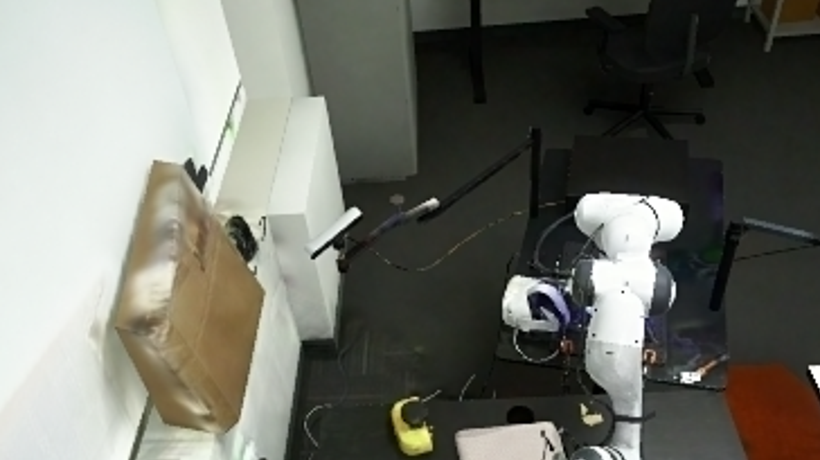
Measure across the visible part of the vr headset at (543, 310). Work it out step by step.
Physical size ≈ 17.7 cm
Edges: (502, 310), (567, 310)
Size in the image = 567 - 502 = 65 px
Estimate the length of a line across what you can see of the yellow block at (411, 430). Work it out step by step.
Physical size ≈ 13.9 cm
Edges: (407, 399), (415, 455)
Size in the image = sqrt((415 - 407)^2 + (455 - 399)^2) = 57 px
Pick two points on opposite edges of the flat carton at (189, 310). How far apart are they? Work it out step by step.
Physical size ≈ 61.1 cm
Edges: (167, 423), (210, 207)
Size in the image = sqrt((210 - 167)^2 + (423 - 207)^2) = 220 px
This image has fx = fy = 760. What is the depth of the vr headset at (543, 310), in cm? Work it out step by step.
Distance = focal length * physical size / size in the image = 760 * 17.7 / 65 = 207.0 cm
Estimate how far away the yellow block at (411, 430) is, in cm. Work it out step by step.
Distance = focal length * physical size / size in the image = 760 * 13.9 / 57 = 185.3 cm
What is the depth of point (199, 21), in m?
2.691
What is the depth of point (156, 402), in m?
1.975
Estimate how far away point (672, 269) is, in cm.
228.6
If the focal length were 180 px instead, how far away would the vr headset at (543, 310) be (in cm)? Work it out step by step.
Distance = focal length * physical size / size in the image = 180 * 17.7 / 65 = 49.0 cm
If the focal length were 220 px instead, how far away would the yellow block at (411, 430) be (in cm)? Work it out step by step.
Distance = focal length * physical size / size in the image = 220 * 13.9 / 57 = 53.6 cm
